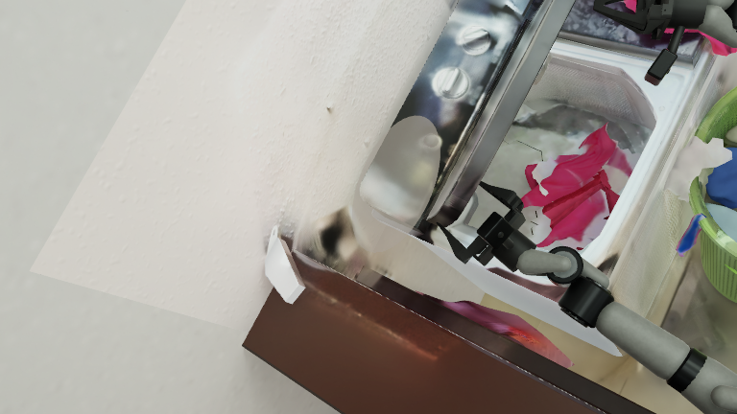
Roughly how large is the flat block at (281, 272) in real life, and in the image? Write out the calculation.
Actual span ≈ 10.0 cm
Edges: (271, 248), (294, 301)
Apparent span = √((294 − 271)² + (301 − 248)²) = 58 px
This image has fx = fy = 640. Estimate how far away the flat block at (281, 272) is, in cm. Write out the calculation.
Distance from the camera = focal length × actual span / apparent span = 640 × 10.0 / 58 = 110.3 cm
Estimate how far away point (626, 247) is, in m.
1.158
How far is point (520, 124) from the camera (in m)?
1.456
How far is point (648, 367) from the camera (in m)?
0.911
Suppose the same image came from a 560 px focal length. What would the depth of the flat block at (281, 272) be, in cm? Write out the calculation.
Distance from the camera = focal length × actual span / apparent span = 560 × 10.0 / 58 = 96.6 cm
